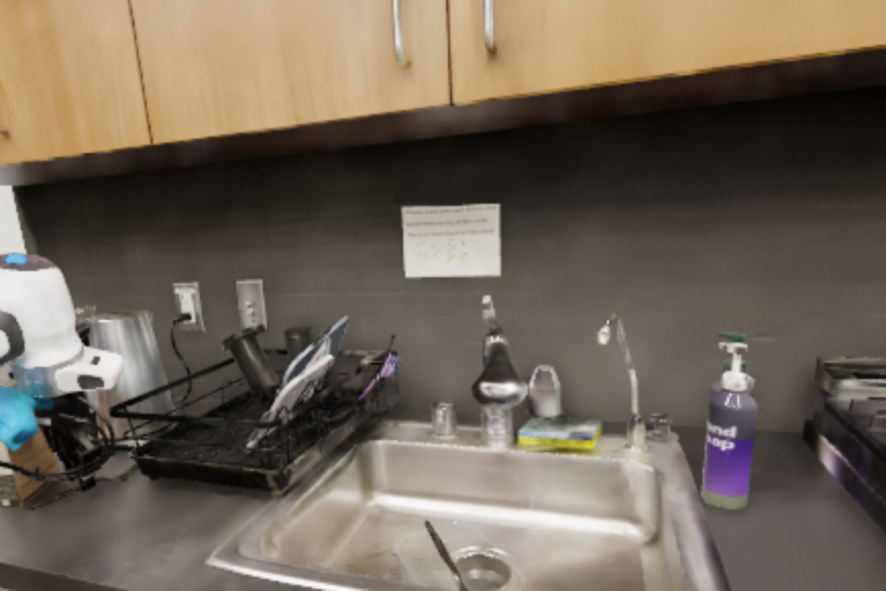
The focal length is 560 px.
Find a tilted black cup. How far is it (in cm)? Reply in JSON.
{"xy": [257, 367], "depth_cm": 106.3}
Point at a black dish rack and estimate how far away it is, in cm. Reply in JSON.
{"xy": [278, 469], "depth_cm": 77.0}
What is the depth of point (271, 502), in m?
0.782
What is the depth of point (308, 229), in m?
1.104
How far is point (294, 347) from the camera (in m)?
1.091
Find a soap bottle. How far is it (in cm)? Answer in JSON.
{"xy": [734, 398], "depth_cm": 66.6}
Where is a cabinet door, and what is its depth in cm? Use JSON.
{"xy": [58, 19], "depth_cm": 83.4}
